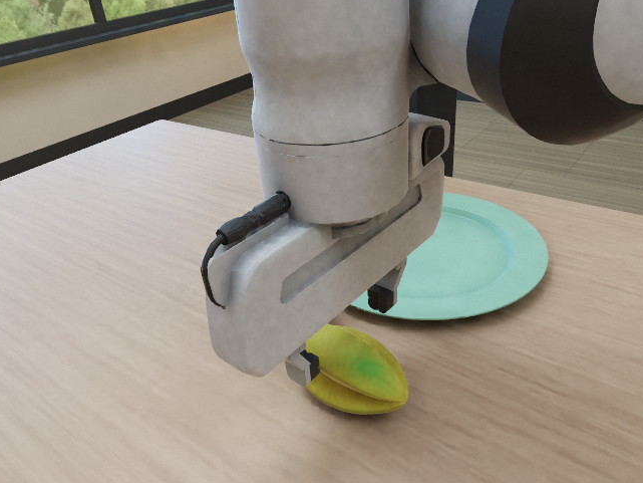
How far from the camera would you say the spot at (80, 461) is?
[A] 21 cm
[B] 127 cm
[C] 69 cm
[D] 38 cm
D
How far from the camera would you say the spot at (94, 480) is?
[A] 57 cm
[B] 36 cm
B
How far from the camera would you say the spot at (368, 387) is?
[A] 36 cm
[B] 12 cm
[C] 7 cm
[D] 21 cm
A
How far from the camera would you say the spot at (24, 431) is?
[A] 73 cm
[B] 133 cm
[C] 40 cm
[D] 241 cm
C
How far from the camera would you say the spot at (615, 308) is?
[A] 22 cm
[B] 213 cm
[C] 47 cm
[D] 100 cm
C
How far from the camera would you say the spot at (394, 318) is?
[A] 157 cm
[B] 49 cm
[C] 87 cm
B
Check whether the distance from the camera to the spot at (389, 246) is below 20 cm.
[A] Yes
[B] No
B
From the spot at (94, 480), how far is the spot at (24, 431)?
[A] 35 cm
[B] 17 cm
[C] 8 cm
C
